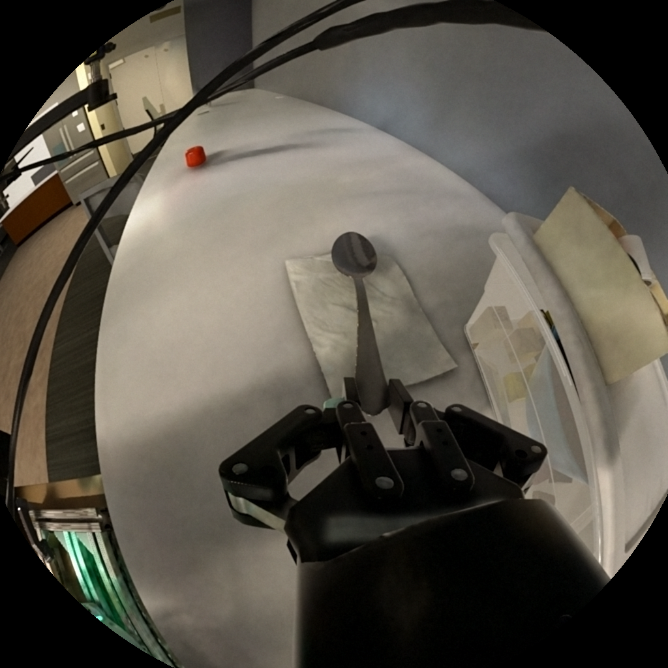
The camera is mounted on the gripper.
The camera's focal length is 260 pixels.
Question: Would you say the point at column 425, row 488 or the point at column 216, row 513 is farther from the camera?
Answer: The point at column 216, row 513.

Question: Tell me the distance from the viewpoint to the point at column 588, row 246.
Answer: Approx. 10.6 centimetres.

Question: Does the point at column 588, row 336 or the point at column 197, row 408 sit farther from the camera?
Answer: The point at column 197, row 408.

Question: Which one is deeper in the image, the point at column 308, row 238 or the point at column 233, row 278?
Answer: The point at column 308, row 238.

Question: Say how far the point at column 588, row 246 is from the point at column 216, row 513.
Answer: Approx. 34.5 centimetres.

